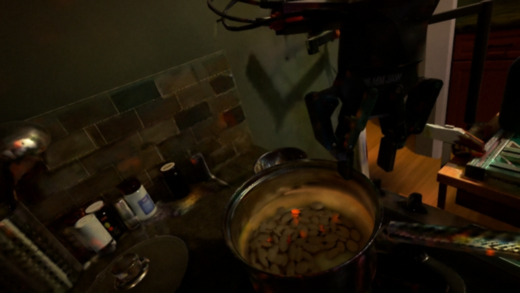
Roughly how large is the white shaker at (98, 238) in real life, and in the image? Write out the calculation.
Actual size ≈ 9.4 cm
Opposite edges: (81, 218), (111, 252)
Size in the image = √((111 - 81)² + (252 - 218)²) = 45 px
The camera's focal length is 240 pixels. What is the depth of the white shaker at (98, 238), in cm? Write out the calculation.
Depth = focal length · actual size / size in the image = 240 · 9.4 / 45 = 50.1 cm
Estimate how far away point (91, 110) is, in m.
0.508
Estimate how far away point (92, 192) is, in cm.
54.6
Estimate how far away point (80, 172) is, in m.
0.523
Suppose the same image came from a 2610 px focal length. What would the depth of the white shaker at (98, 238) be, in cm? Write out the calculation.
Depth = focal length · actual size / size in the image = 2610 · 9.4 / 45 = 545.2 cm
